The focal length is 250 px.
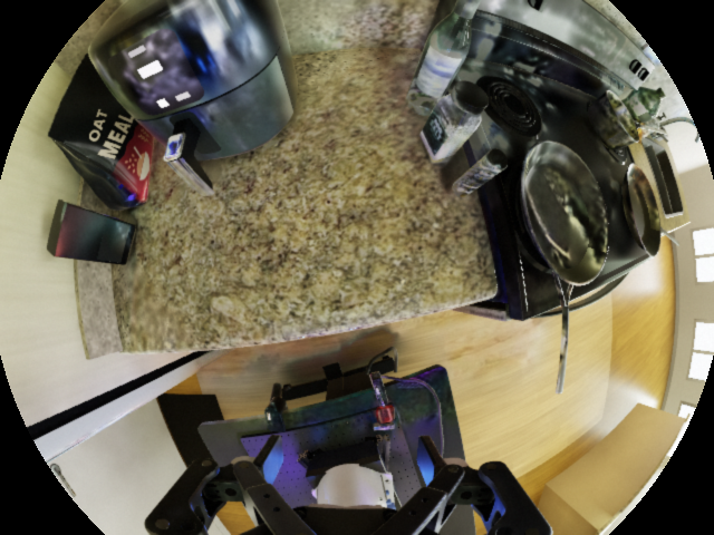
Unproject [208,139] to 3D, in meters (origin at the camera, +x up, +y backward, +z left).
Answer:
(0.201, -0.315, 0.234)

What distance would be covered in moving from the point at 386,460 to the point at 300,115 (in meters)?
0.78

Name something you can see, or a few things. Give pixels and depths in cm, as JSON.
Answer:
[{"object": "black air fryer", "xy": [212, 40], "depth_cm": 15.9}, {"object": "pot", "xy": [607, 127], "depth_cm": 35.2}, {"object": "dark pan", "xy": [548, 171], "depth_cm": 37.1}, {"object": "dark carton", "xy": [108, 237], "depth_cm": 29.9}, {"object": "clear bottle", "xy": [447, 50], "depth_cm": 25.8}, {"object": "small container", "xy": [441, 137], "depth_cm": 36.6}]

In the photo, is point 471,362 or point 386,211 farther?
point 471,362

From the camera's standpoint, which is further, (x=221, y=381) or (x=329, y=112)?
(x=221, y=381)

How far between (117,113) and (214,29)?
0.33 meters

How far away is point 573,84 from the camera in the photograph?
0.41 metres

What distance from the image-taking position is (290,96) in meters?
0.35

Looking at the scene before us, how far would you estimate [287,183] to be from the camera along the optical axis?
410mm

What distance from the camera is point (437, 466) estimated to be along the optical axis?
0.309 ft

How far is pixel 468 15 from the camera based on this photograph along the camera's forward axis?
19.3 centimetres

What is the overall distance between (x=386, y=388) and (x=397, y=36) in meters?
0.83

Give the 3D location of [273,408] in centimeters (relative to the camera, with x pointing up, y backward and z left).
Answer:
(-33.2, -51.0, 19.5)

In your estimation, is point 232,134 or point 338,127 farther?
point 338,127

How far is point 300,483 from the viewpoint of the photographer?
491mm

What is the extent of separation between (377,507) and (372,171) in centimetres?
44.1

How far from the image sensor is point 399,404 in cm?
53.8

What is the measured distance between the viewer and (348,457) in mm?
459
